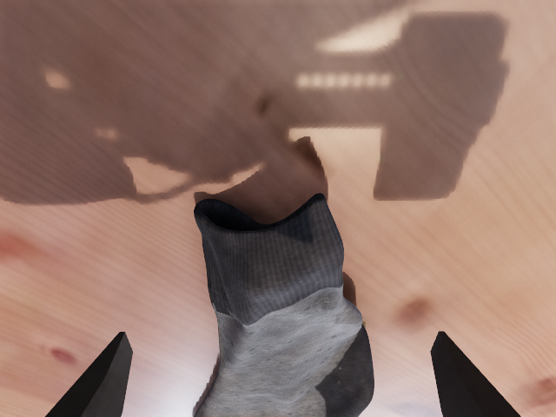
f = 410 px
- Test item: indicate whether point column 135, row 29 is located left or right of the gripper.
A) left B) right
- A) left
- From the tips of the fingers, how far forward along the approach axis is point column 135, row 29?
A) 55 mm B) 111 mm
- A) 55 mm
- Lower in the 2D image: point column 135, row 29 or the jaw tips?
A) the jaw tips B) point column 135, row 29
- A) the jaw tips
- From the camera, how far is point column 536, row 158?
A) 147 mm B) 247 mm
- A) 147 mm
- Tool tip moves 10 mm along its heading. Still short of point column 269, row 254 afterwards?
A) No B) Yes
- B) Yes
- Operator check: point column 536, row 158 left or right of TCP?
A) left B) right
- B) right
